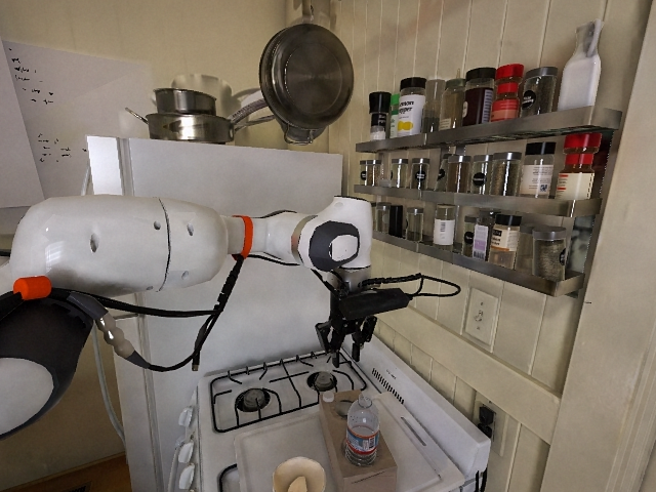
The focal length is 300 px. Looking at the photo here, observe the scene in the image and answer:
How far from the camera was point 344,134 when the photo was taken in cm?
115.7

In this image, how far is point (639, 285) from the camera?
0.422 meters

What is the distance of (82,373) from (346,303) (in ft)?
5.738

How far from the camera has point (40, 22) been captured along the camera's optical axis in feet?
4.071

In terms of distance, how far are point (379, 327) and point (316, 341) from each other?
27.9cm

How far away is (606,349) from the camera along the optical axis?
1.518 ft

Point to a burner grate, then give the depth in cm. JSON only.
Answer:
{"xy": [213, 413], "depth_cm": 84.3}

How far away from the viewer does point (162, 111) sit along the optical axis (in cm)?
91.8

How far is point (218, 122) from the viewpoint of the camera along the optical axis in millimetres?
926

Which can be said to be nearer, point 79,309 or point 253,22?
point 79,309

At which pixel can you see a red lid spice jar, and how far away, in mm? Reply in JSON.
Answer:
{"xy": [509, 99], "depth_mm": 524}

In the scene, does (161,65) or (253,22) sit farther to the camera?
(253,22)

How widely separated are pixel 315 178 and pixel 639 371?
893 mm

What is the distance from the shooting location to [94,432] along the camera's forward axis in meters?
1.662

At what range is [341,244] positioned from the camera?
50.4cm

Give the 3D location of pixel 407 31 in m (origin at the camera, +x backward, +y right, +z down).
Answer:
(-0.812, 0.215, -0.578)

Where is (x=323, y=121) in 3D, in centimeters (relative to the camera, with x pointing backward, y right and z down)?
(-80.9, -1.1, -33.2)

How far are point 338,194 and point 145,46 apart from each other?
45.86 inches

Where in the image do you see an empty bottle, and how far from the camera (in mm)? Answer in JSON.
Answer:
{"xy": [363, 410], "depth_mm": 572}

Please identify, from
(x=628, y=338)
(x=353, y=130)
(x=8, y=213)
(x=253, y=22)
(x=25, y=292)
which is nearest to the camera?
(x=25, y=292)

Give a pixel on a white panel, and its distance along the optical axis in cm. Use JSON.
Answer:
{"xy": [137, 395], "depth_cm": 95.2}

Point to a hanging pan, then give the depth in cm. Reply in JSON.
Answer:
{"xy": [318, 59], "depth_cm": 74.4}
